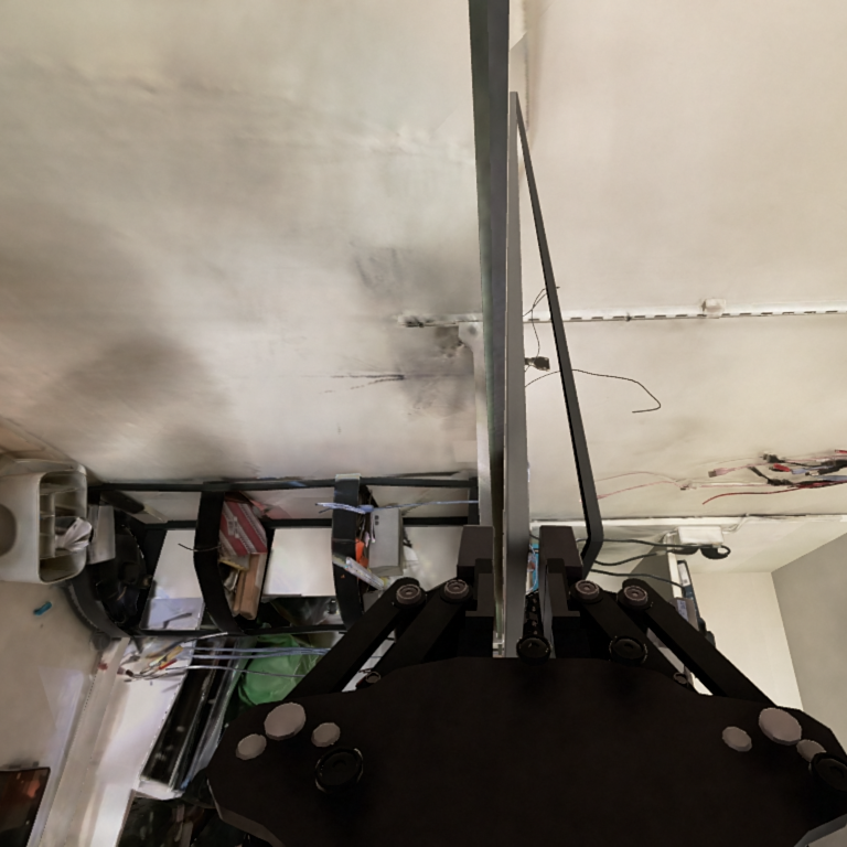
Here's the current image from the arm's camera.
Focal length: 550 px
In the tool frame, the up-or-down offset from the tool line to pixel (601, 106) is 0.16 meters up.
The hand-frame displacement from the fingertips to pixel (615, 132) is 0.09 meters to the right, 0.14 meters up and 0.39 meters forward.
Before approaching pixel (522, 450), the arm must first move 0.00 meters to the right and 0.02 meters up.
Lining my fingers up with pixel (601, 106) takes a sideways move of 0.08 meters to the right.
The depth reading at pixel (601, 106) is 0.44 meters.
